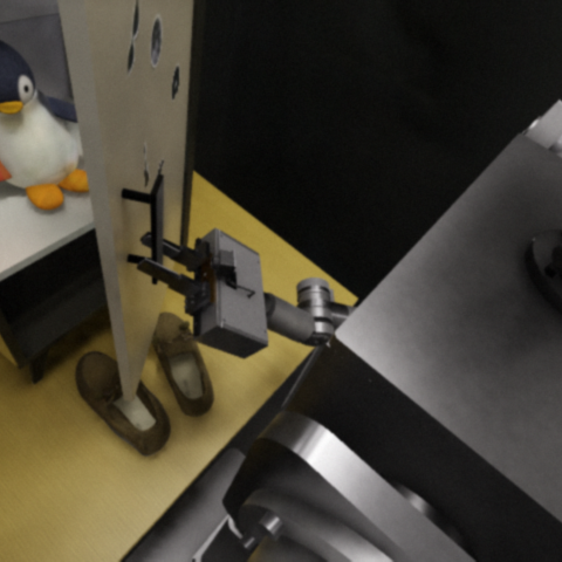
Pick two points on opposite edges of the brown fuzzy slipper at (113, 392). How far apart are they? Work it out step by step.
Actual span ~ 23.7 cm
Edges: (80, 358), (164, 444)
Apparent span = sqrt((164 - 80)**2 + (444 - 358)**2) = 120 px
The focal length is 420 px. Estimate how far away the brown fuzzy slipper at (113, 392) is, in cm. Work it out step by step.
Depth = focal length * actual span / apparent span = 420 * 23.7 / 120 = 83.0 cm
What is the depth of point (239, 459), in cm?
149.4
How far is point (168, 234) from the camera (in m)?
0.73
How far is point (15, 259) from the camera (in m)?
0.59
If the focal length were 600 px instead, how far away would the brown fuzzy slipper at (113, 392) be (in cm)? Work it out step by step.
Depth = focal length * actual span / apparent span = 600 * 23.7 / 120 = 118.5 cm
